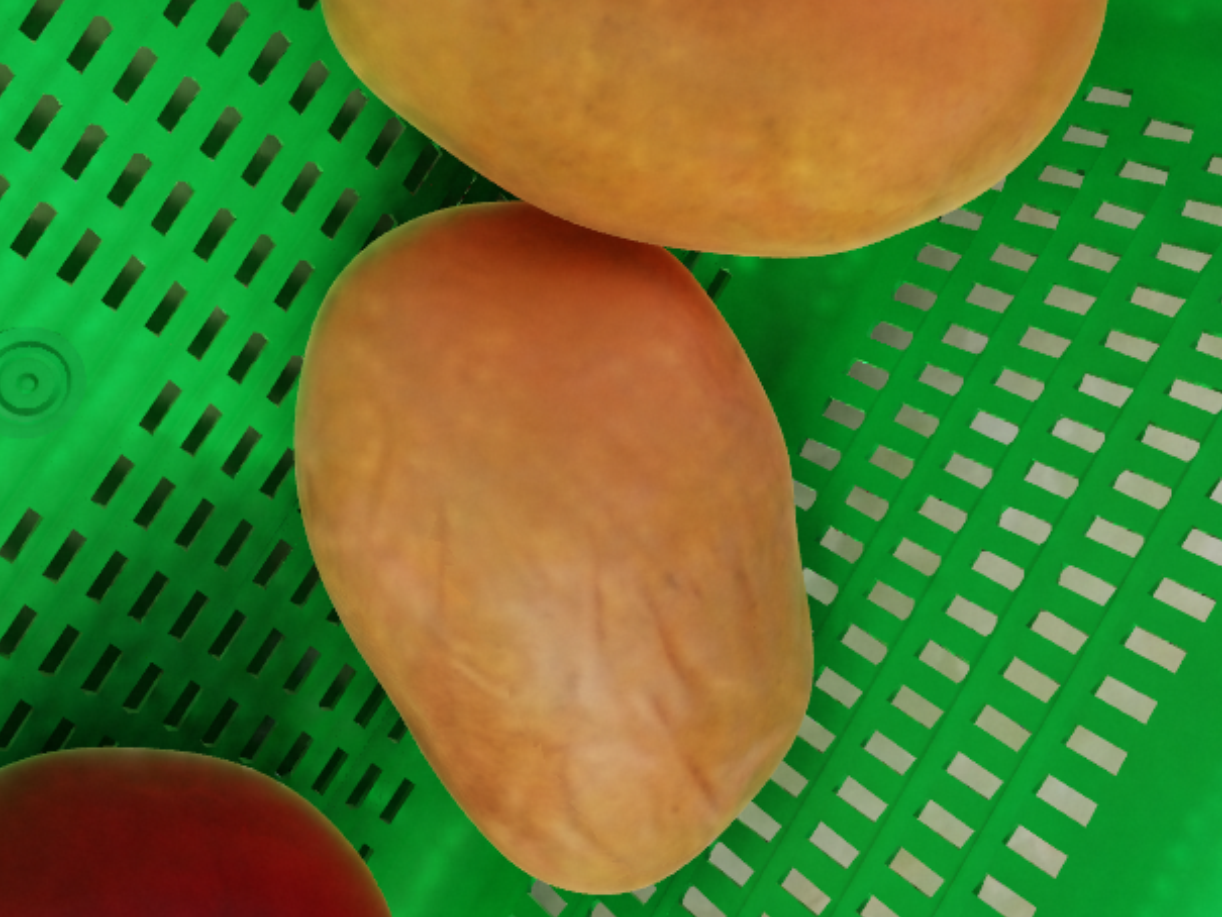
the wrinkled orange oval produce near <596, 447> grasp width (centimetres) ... 6.0
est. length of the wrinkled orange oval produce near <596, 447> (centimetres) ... 8.6
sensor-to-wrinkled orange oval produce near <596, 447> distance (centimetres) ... 17.5
